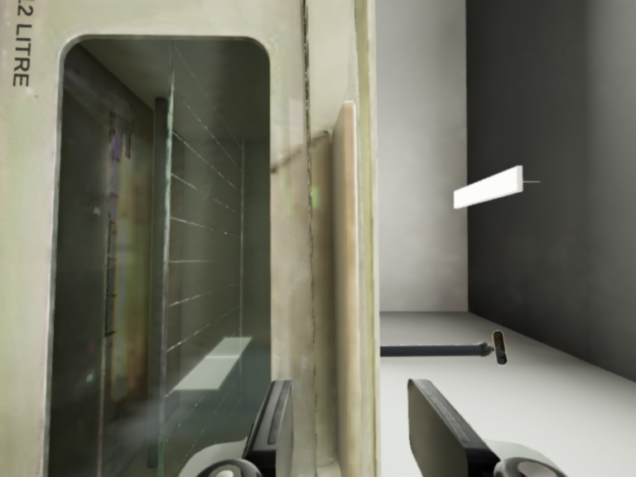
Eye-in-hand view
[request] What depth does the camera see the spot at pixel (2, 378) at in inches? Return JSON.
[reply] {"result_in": 4.5}
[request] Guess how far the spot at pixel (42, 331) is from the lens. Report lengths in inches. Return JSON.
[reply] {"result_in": 4.6}
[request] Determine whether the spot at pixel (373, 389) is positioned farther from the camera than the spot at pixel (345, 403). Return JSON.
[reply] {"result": true}
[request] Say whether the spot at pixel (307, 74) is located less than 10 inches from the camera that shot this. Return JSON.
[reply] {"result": true}
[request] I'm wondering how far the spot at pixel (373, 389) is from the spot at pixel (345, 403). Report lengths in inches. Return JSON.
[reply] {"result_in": 1.1}
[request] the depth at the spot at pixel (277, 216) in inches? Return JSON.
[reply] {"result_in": 4.8}
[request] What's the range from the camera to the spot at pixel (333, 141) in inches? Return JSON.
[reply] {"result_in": 4.7}
